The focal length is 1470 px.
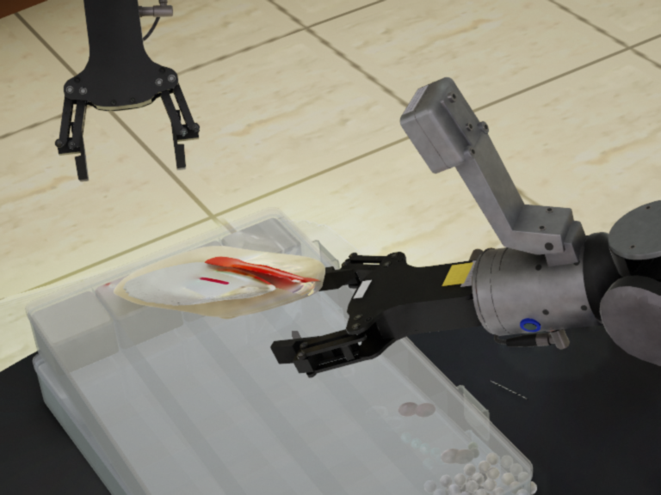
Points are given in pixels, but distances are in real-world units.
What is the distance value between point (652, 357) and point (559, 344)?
0.324 ft

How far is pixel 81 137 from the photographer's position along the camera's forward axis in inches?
45.53

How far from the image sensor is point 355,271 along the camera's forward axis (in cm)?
104.4

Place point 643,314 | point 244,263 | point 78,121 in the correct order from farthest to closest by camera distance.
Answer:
point 78,121, point 244,263, point 643,314

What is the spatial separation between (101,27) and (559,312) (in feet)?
1.498

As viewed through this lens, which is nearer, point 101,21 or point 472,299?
point 472,299

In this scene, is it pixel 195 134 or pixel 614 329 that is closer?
pixel 614 329

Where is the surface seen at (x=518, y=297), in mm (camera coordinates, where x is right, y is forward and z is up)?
(118, 924, -32)

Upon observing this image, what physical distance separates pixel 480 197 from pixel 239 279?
18.9cm

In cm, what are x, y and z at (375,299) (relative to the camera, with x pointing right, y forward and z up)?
(3.0, 98.8, -3.5)

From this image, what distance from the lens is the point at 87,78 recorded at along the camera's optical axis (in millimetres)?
1154

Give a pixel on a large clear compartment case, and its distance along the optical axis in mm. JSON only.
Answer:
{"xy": [87, 441], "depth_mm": 1054}

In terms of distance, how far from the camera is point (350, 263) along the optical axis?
1059 millimetres

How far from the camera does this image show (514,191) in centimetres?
91.9

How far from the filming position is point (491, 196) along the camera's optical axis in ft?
2.940

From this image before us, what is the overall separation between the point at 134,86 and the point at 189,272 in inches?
8.44

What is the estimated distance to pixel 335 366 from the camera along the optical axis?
0.984 meters

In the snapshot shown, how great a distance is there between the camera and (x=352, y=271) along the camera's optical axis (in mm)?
1044
